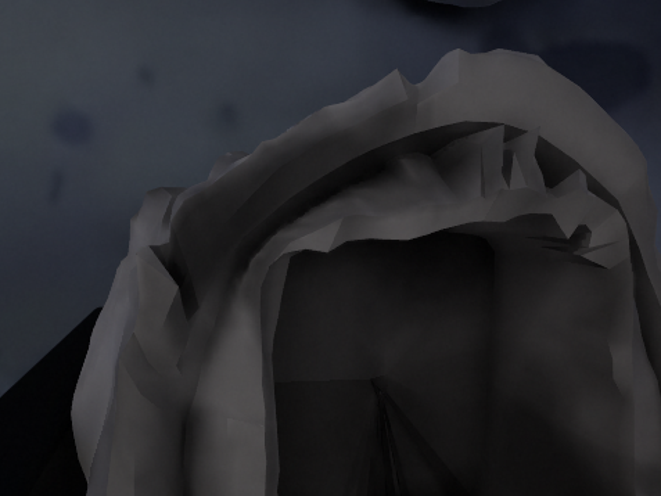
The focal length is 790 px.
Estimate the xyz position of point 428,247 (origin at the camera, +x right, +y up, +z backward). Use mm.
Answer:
(10, 0, -85)

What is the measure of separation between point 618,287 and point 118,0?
17.4 cm

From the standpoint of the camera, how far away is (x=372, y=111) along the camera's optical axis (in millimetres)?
63

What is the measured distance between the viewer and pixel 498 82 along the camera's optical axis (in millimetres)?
66

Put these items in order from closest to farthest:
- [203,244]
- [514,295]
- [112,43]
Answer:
[203,244], [514,295], [112,43]

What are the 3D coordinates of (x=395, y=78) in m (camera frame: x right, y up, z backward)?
(0.005, 0.014, -0.065)

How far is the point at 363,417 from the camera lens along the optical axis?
85 millimetres

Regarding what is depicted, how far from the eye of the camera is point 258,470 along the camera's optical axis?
55 millimetres

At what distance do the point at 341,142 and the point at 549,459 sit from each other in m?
0.03

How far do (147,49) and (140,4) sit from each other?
0.47 inches

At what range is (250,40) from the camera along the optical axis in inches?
8.13

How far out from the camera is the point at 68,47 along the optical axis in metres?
0.20

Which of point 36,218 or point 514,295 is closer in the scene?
point 514,295

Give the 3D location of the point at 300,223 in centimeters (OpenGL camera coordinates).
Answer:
(-0.2, 0.2, -6.0)

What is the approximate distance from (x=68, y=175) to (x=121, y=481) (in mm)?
161

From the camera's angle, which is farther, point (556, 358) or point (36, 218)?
point (36, 218)

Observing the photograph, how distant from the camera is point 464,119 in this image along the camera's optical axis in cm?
6.5

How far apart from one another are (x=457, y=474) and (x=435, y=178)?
1.51 inches

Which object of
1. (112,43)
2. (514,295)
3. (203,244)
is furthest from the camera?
(112,43)

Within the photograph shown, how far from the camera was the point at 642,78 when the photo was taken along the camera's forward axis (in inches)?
8.60

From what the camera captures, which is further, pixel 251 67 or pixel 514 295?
pixel 251 67

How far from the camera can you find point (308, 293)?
83 millimetres

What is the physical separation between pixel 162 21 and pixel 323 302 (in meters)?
0.14
